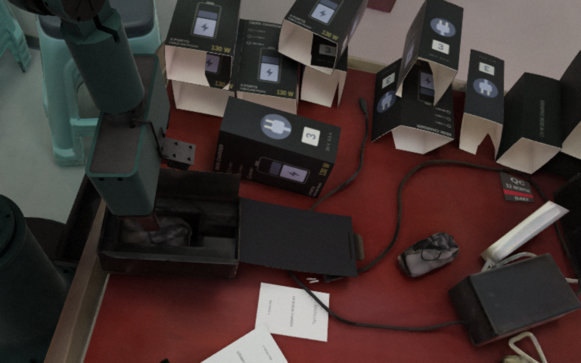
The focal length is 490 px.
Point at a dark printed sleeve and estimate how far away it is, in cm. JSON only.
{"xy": [243, 145], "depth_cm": 74.3}
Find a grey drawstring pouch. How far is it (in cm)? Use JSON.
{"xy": [433, 246], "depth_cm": 77.8}
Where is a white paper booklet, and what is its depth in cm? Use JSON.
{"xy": [290, 303], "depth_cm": 71.3}
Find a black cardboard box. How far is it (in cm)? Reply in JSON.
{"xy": [222, 222], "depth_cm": 70.2}
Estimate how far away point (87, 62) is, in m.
0.390
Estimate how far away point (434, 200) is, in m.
0.869
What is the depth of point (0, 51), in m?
1.602
